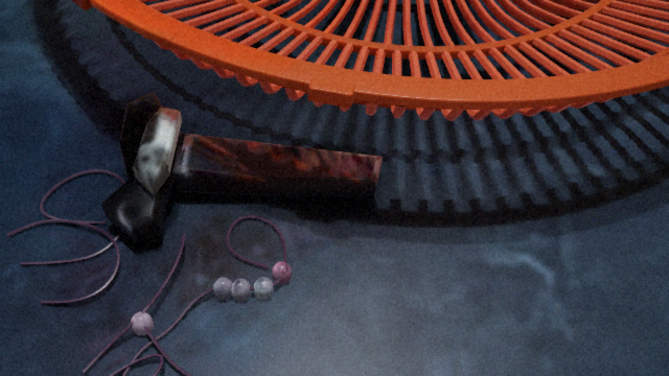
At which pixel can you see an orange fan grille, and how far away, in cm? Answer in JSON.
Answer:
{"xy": [450, 97], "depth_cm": 17.5}

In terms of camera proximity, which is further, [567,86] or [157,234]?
[157,234]

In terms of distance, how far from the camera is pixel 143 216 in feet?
0.648

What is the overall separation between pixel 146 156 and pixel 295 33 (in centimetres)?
7.7

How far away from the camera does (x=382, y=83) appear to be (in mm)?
178

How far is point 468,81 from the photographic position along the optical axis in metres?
0.179

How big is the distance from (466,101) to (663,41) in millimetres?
105

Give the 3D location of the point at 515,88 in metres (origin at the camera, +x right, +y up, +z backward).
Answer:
(0.047, 0.026, -0.178)

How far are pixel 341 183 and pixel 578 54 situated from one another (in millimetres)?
97

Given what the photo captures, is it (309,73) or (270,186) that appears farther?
(270,186)

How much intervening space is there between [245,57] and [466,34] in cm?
10.2

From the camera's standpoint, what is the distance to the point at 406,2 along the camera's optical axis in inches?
10.40

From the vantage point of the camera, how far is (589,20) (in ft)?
0.825

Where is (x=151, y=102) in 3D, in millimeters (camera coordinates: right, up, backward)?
(-61, 28, -226)

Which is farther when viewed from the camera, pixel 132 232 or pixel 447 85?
pixel 132 232

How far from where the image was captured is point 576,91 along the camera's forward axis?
0.584ft

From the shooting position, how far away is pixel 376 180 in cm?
21.2

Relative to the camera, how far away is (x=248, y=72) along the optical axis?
181mm
